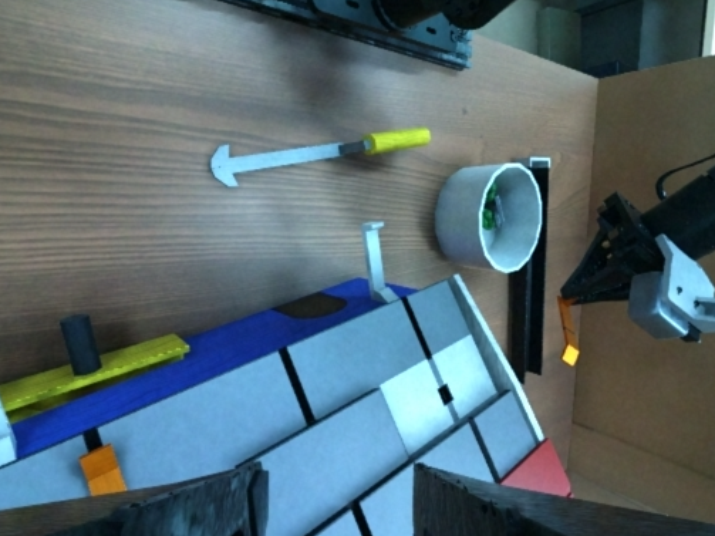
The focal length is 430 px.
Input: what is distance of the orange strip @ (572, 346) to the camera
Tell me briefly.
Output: Depth: 396 millimetres.
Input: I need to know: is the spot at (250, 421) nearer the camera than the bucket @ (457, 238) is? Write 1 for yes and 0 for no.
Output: 1
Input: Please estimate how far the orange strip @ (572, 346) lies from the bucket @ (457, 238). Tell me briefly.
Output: 203 millimetres
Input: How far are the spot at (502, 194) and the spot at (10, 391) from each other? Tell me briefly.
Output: Somewhere around 596 millimetres.
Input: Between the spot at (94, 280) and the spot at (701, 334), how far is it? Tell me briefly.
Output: Straight line: 890 millimetres.
